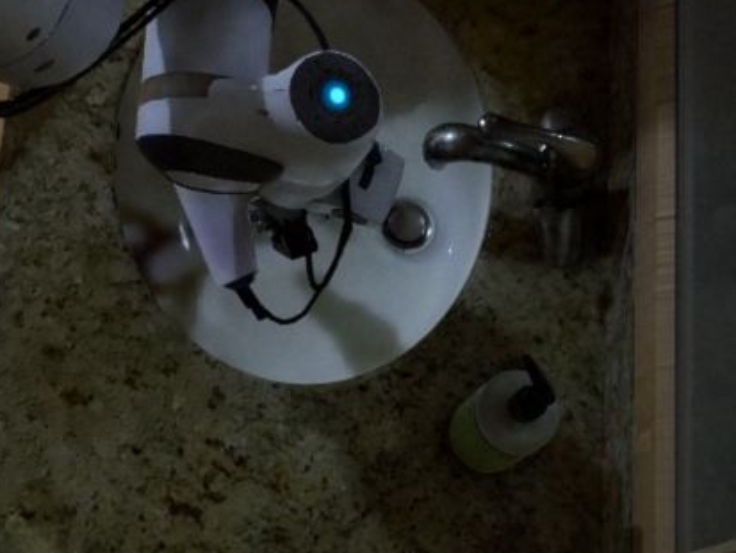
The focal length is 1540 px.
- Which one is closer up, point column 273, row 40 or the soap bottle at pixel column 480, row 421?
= soap bottle at pixel column 480, row 421
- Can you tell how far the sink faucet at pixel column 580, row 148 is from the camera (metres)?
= 1.31
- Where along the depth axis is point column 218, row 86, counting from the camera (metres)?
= 1.11
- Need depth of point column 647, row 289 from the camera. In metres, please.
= 1.28
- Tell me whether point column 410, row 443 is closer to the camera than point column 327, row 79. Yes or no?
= No
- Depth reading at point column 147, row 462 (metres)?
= 1.28
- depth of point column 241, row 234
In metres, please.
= 1.24
